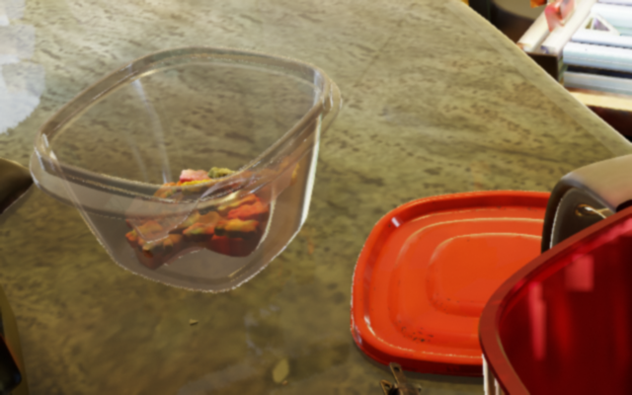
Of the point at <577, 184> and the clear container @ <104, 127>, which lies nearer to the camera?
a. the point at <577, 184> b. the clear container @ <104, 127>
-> a
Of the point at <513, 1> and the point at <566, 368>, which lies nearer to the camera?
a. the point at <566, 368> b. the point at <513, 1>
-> a
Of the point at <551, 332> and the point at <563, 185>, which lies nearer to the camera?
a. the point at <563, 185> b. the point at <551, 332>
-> b
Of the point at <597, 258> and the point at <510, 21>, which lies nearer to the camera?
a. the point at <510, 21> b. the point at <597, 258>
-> b
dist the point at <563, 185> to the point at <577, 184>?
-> 0.011m
